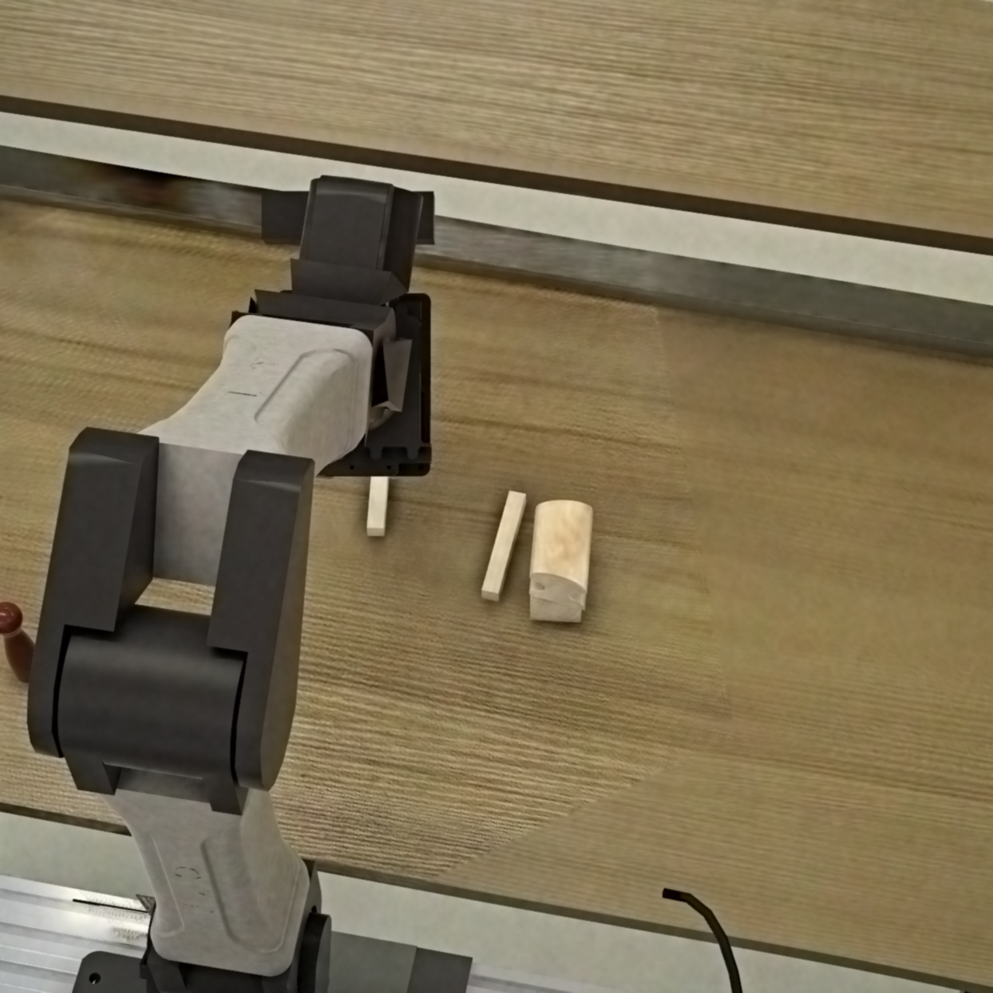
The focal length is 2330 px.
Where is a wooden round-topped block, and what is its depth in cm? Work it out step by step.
Pixel: (562, 559)
Edges: (557, 601), (564, 500)
Span in pixels = √((564 - 557)² + (601 - 500)²) = 101 px
True span ≈ 5.7 cm
Distance from the camera = focal length × true span / span in pixels = 2330 × 5.7 / 101 = 131.5 cm
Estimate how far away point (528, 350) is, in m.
1.44
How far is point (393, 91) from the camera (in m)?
1.38
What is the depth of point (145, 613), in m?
0.88
